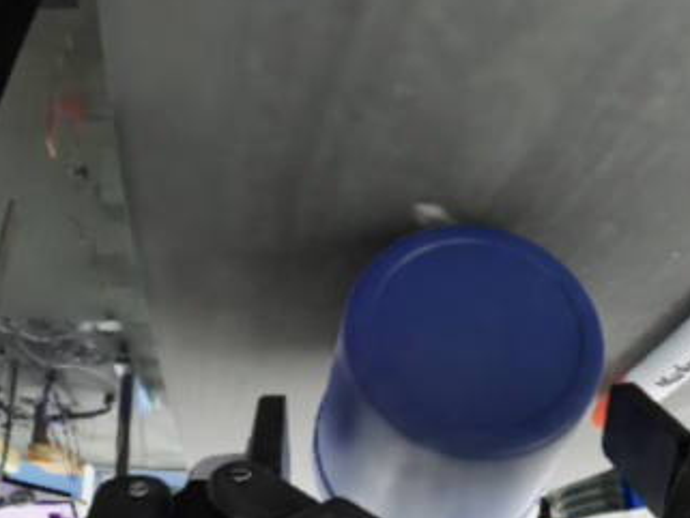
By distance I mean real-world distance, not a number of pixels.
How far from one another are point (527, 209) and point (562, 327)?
0.096 ft

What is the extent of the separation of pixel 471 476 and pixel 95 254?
1693mm

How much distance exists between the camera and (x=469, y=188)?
0.424ft

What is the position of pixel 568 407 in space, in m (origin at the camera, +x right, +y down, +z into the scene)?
(0.043, 0.029, 0.112)

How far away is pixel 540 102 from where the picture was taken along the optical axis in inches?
4.17

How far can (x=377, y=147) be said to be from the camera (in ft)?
0.383

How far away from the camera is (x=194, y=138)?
0.112 metres

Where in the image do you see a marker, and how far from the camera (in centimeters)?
(667, 375), 21.4 centimeters

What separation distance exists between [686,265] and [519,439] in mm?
95

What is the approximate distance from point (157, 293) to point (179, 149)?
0.210ft

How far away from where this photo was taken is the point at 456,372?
0.387ft

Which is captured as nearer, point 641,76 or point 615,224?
point 641,76

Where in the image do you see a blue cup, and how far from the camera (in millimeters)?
[422,372], 118 millimeters

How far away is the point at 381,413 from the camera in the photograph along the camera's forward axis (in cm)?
11.4

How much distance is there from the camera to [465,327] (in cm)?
12.4

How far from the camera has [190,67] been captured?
0.316 ft

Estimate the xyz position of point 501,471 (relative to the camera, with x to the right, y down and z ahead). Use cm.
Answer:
(3.0, 4.2, 11.4)

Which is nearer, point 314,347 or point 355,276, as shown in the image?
point 355,276
